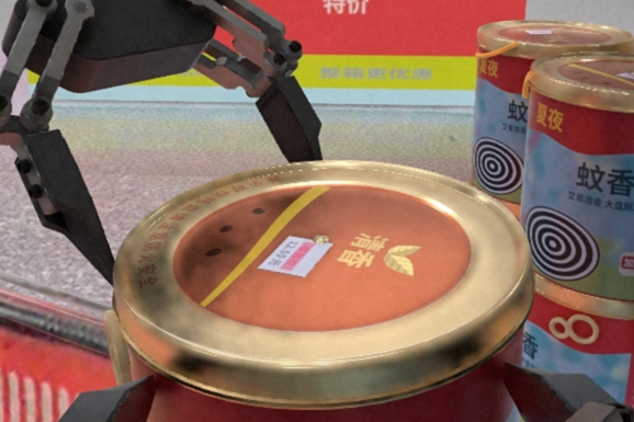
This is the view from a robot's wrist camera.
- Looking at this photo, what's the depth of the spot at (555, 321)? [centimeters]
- 52.7 cm
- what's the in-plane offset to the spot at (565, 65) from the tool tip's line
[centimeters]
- right 19.0 cm; up 11.8 cm
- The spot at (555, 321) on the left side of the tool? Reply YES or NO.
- NO
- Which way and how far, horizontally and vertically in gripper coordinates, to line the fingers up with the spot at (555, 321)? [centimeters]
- right 17.2 cm; down 6.4 cm
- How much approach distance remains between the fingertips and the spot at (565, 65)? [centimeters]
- 32.5 cm
